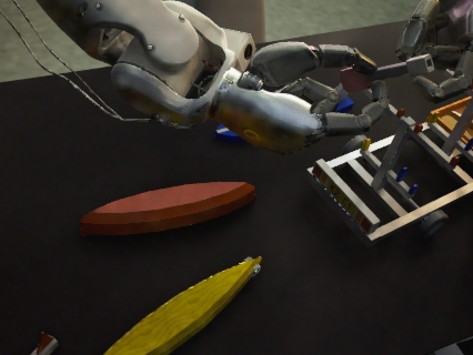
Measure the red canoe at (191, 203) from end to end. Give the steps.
Real span ~ 22.8 cm
Opposite edges: (80, 224), (255, 192)
Apparent span = sqrt((255 - 80)**2 + (224 - 192)**2) = 178 px
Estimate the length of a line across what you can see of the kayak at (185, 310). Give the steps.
Real span ~ 4.6 cm
Opposite edges: (175, 296), (200, 330)
Apparent span = sqrt((200 - 175)**2 + (330 - 296)**2) = 42 px
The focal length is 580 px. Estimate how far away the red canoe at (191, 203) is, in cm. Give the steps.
Depth = focal length * real span / apparent span = 580 * 22.8 / 178 = 74.3 cm
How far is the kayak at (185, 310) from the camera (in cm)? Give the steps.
Depth = focal length * real span / apparent span = 580 * 4.6 / 42 = 63.5 cm
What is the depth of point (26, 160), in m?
0.783
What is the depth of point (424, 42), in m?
0.611
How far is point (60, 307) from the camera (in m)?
0.644
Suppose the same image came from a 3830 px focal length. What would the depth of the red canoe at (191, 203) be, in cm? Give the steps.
Depth = focal length * real span / apparent span = 3830 * 22.8 / 178 = 490.6 cm
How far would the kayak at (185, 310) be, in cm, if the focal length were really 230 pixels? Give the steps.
Depth = focal length * real span / apparent span = 230 * 4.6 / 42 = 25.2 cm
